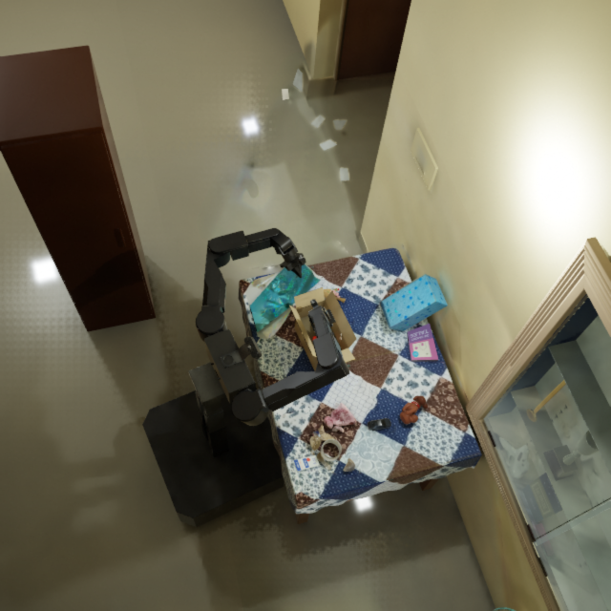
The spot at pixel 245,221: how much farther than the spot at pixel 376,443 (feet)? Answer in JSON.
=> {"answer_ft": 4.7}
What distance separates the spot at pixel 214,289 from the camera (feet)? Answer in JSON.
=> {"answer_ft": 9.4}
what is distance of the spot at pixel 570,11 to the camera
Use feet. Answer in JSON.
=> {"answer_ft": 6.1}
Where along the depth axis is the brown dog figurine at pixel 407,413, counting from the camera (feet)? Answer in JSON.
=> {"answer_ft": 9.7}
